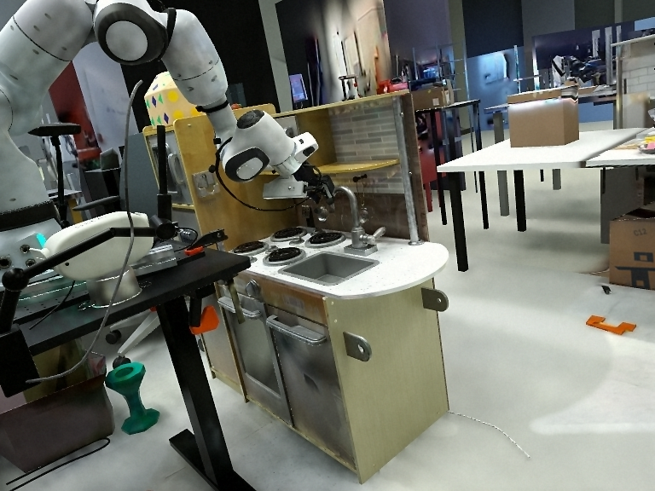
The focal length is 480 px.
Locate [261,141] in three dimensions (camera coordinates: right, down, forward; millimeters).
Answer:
(-157, -246, 1131)

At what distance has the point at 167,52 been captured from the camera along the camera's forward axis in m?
0.929

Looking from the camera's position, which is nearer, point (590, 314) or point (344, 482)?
point (344, 482)

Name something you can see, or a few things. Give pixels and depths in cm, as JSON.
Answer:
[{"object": "green stand", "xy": [129, 373], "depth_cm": 168.2}, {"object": "oven door", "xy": [263, 363], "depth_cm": 156.9}, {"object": "sink basin", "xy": [334, 266], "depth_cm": 141.1}, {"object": "tap spout", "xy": [351, 194], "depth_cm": 133.6}]

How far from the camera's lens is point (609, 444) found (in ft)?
4.177

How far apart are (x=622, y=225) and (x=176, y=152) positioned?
1812 mm

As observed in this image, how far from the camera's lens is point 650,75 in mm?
2338

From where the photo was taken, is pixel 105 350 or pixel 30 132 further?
pixel 105 350

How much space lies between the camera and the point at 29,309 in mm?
910

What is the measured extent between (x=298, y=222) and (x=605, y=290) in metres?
1.360

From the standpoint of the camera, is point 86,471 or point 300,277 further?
point 86,471

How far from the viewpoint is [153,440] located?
164.6cm

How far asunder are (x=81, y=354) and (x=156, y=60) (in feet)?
3.740

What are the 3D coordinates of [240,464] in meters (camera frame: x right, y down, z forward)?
(-0.264, 0.666, 1.454)

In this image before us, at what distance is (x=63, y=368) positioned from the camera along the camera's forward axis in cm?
156.5

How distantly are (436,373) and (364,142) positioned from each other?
729mm

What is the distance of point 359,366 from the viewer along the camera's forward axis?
4.049ft

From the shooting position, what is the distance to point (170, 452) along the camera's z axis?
5.144 feet
